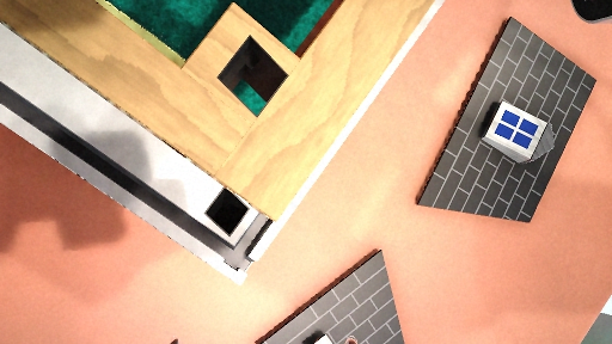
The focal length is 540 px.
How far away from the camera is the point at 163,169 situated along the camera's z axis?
18.0cm

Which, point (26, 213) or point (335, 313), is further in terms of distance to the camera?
point (335, 313)

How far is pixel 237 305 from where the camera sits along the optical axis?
0.27m

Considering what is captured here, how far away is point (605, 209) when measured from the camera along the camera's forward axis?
0.33 m

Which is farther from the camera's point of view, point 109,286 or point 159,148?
point 109,286

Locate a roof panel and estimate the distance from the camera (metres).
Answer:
(503,171), 0.303 metres

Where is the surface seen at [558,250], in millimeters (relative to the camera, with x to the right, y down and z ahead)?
(150, 46, 322)

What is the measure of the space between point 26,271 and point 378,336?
0.566 feet

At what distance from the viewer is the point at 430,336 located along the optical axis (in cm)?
29.9

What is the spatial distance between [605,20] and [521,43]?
12.4 centimetres

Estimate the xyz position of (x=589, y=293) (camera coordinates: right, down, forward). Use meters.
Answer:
(0.172, 0.074, 0.330)

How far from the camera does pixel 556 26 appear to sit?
31.5 centimetres

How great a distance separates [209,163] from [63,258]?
6.37 inches

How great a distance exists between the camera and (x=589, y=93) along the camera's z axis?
1.044 ft

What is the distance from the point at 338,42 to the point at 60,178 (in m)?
0.17

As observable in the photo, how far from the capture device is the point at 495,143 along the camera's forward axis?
0.966ft

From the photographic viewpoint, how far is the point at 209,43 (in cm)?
11.3

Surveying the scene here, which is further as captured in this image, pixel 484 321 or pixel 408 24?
pixel 484 321
